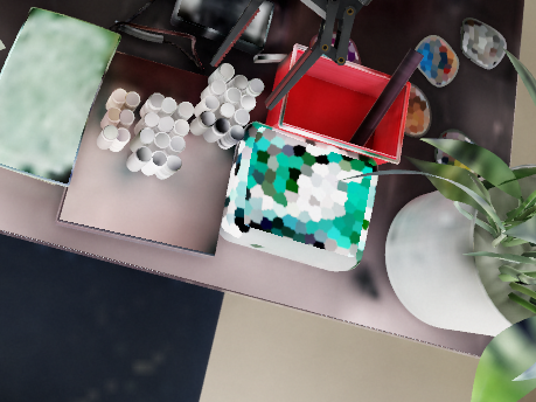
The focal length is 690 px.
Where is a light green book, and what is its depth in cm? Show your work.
Pixel: (51, 106)
Endpoints: (19, 172), (73, 17)
Size in the image = sqrt((73 - 19)^2 + (172 - 17)^2) = 164 px
Real size: about 16.0 cm
Distance from the camera = focal length * real size / size in the image = 690 * 16.0 / 164 = 67.3 cm
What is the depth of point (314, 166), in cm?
70.8
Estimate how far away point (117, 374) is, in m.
0.90
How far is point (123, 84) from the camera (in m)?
0.69
